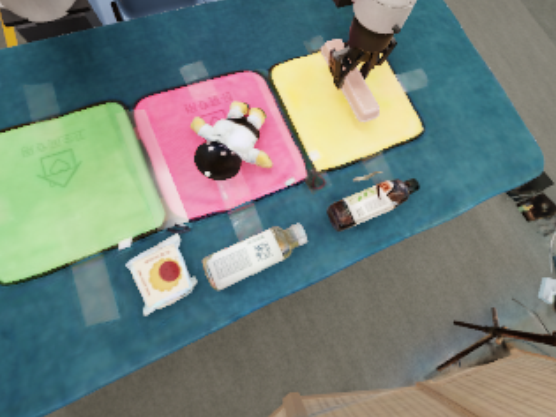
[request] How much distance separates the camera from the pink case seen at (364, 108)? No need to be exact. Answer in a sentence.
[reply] I'd say 59 cm.
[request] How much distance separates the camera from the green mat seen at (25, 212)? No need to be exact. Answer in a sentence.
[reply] I'd say 58 cm.
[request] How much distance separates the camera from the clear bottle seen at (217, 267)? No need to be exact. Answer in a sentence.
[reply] I'd say 51 cm.
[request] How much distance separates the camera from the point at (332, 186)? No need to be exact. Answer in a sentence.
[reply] I'd say 62 cm.
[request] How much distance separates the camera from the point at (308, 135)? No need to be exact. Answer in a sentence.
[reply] I'd say 65 cm.
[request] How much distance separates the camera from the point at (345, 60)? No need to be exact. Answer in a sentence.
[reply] I'd say 56 cm.
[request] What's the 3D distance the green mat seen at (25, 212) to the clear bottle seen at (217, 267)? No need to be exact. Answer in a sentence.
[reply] It comes to 37 cm.
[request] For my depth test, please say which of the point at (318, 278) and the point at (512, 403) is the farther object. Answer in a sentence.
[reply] The point at (512, 403) is further away.
